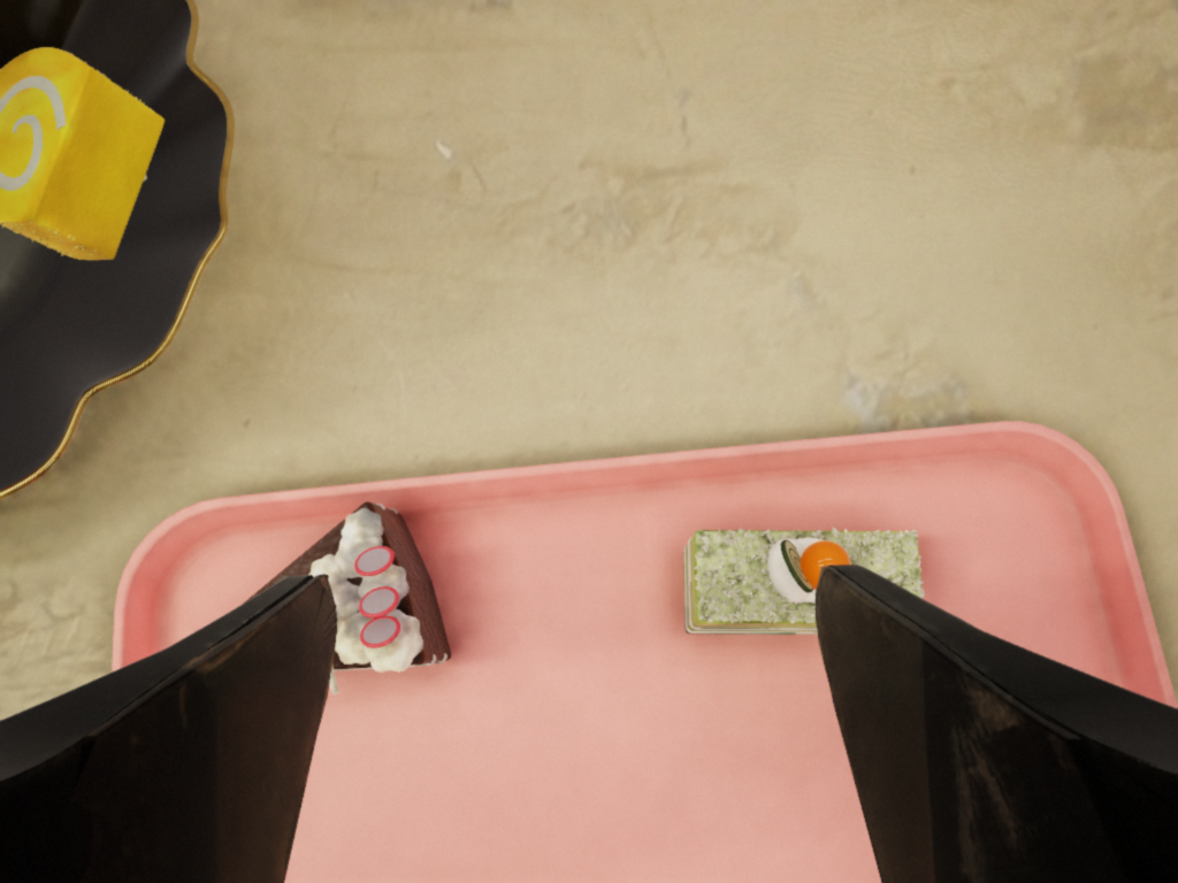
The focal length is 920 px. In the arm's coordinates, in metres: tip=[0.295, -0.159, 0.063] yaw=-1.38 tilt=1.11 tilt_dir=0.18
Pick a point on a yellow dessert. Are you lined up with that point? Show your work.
Yellow dessert: pixel (50, 117)
Where the gripper would land if it went straight down: (578, 638)
Error right in the picture ≈ -0.157 m
Error up in the picture ≈ 0.156 m
Picture right, in the arm's axes = (cos(yaw), sin(yaw)) = (cos(-1.38), sin(-1.38)) = (0.190, -0.982)
Picture up, in the arm's axes = (-sin(yaw), cos(yaw)) = (0.982, 0.190)
Move = error right × picture right + error up × picture up = -0.157 × (0.190, -0.982) + 0.156 × (0.982, 0.190) = (0.123, 0.184) m
Target = tip + move = (0.295, -0.159) + (0.123, 0.184) = (0.418, 0.025) m
Distance to move = √(0.123² + 0.184²) = 0.221 m
Lined up (within 0.02 m)? 0.221 ≥ 0.02, so no
